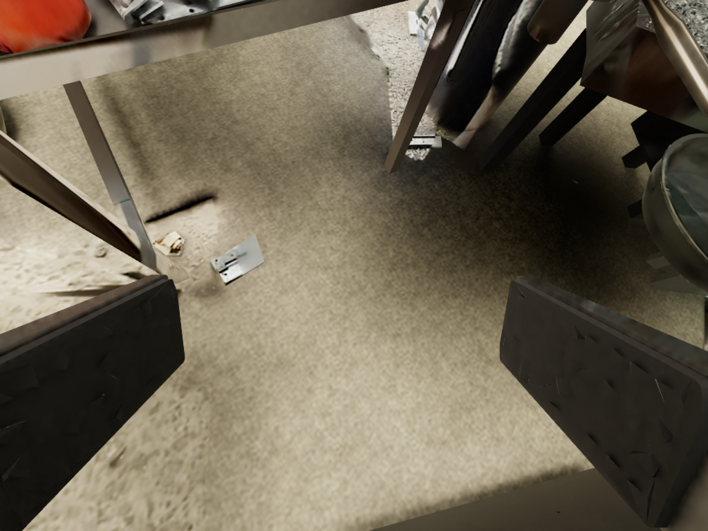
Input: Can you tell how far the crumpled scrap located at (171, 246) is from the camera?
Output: 664 mm
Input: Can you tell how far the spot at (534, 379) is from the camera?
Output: 67 mm
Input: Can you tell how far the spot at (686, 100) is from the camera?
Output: 459 mm
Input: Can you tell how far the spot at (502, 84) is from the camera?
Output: 760 mm
